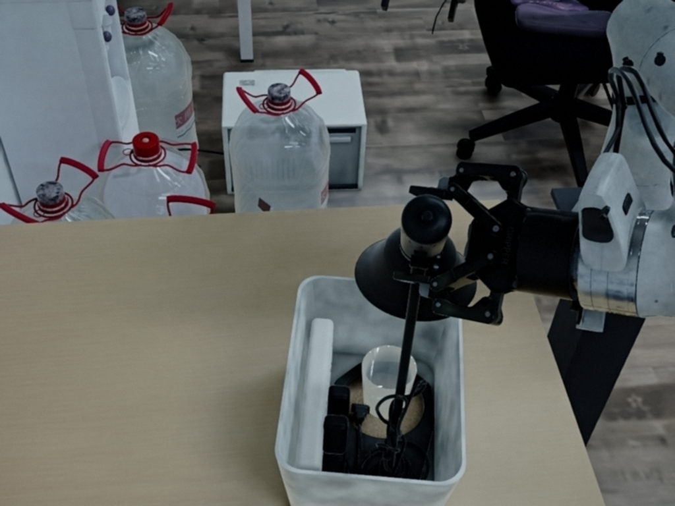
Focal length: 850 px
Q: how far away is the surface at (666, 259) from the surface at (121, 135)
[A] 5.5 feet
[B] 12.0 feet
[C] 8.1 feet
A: [A] 5.5 feet
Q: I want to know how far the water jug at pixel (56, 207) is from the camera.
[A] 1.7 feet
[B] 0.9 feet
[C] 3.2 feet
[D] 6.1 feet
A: [D] 6.1 feet
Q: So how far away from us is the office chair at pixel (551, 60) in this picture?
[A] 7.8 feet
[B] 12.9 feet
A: [A] 7.8 feet
